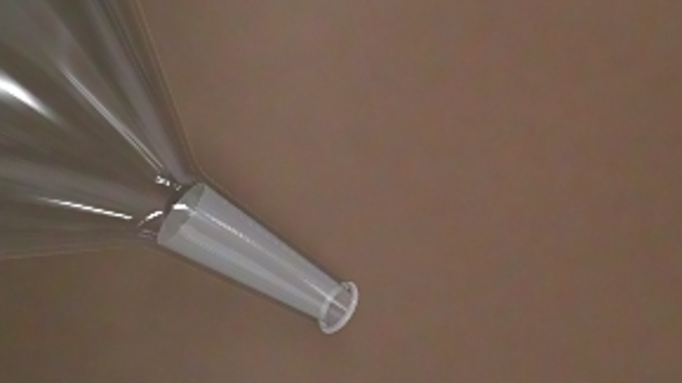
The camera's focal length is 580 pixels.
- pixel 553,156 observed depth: 17.6 centimetres.
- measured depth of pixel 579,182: 17.6 centimetres.
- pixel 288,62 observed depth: 16.3 centimetres.
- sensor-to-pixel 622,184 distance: 18.0 centimetres.
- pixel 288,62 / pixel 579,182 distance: 9.7 centimetres.
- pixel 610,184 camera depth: 17.8 centimetres.
